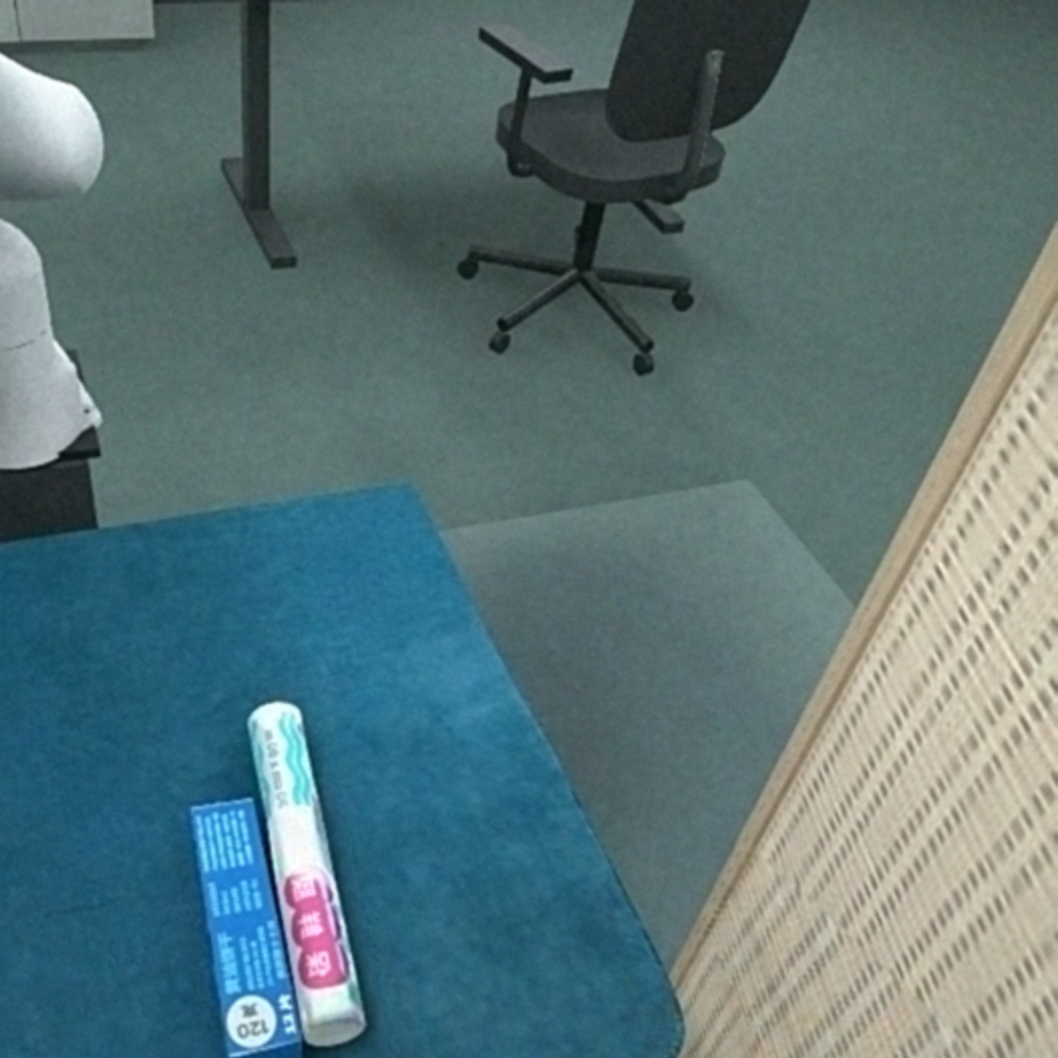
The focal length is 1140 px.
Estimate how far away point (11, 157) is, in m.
0.998
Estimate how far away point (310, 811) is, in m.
0.935
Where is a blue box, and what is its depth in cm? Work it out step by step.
Position in the image: (248, 928)
Opposite edges: (209, 943), (279, 932)
Span in pixels = sqrt((279 - 209)^2 + (943 - 932)^2) = 71 px
Real span: about 5.2 cm
Depth = focal length * real span / span in pixels = 1140 * 5.2 / 71 = 83.5 cm
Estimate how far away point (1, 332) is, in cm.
114.9
